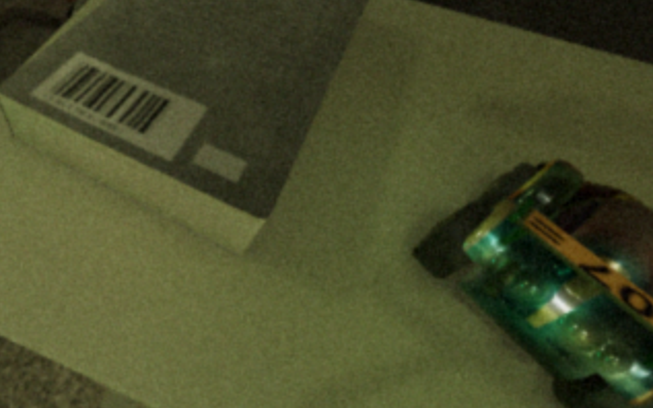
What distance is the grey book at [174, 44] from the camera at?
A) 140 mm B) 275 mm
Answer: A
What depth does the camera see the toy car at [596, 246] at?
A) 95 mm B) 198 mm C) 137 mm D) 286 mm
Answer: C
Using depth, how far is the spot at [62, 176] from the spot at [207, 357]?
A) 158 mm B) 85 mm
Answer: B
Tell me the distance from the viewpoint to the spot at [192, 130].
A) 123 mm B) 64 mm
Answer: A
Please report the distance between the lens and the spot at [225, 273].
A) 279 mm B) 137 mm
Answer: B
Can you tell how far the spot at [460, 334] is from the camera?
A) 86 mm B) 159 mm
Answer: B
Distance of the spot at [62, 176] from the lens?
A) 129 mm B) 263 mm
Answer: A
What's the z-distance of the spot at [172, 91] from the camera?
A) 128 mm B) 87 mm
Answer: A
